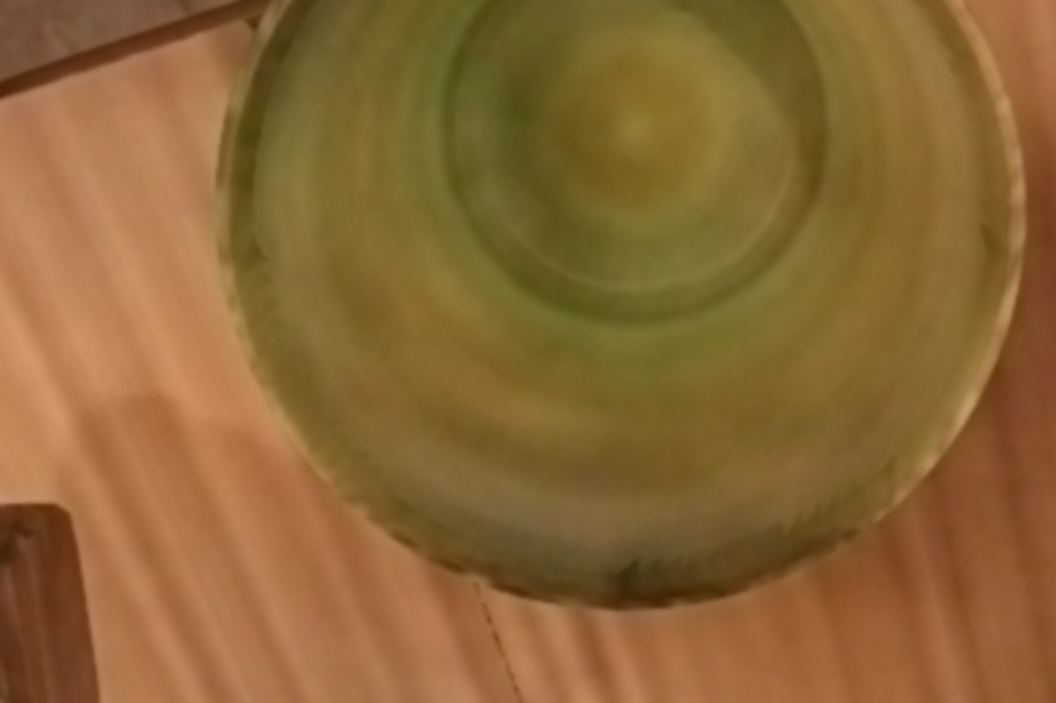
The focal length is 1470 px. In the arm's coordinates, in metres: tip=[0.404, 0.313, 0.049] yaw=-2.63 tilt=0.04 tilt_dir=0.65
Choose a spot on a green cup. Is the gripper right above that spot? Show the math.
Green cup: pixel (462, 300)
Spot straight below the gripper: (612, 443)
Offset right in the image ≈ -0.021 m
Offset up in the image ≈ 0.013 m
Image right, in the arm's axes = (cos(yaw), sin(yaw)) = (cos(-2.63), sin(-2.63)) = (-0.872, -0.490)
Image up, in the arm's axes = (-sin(yaw), cos(yaw)) = (0.490, -0.872)
Move = offset right × image right + offset up × image up = -0.021 × (-0.872, -0.490) + 0.013 × (0.490, -0.872) = (0.025, -0.001) m
Goal = tip + move = (0.404, 0.313) + (0.025, -0.001) = (0.429, 0.312) m
Length of the move = √(0.025² + (-0.001)²) = 0.025 m
Lined up (within 0.02 m)? 0.025 ≥ 0.02, so no
